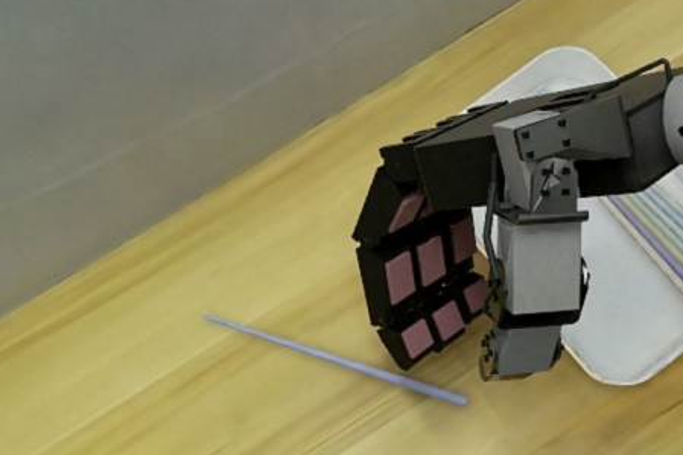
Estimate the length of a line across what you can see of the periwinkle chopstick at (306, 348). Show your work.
Actual span ≈ 24.8 cm
Edges: (204, 314), (466, 402)
Span in the image = √((466 - 204)² + (402 - 314)²) = 276 px
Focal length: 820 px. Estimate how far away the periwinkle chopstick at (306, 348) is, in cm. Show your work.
Distance = focal length × actual span / span in the image = 820 × 24.8 / 276 = 73.7 cm
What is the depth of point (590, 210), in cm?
73.4
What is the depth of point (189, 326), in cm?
74.7
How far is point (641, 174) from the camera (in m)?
0.372
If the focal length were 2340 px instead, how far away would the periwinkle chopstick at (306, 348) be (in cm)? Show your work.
Distance = focal length × actual span / span in the image = 2340 × 24.8 / 276 = 210.3 cm
